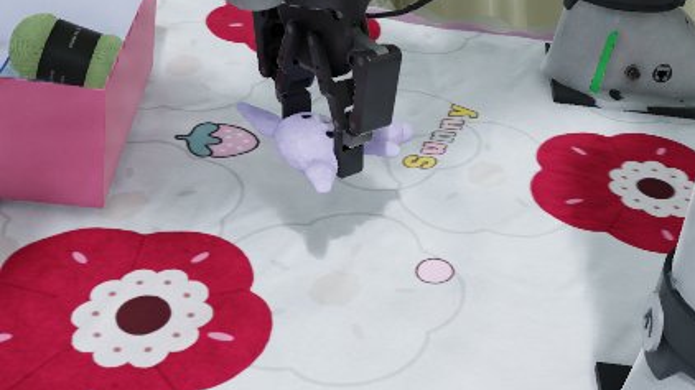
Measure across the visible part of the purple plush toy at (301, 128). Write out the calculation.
Physical span: about 4.2 cm
Endpoints: (278, 152), (317, 113)
Span in pixels = sqrt((317 - 278)^2 + (152 - 113)^2) = 55 px
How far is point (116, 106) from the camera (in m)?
0.74
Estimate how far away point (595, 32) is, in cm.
98.5
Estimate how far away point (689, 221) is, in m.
0.46
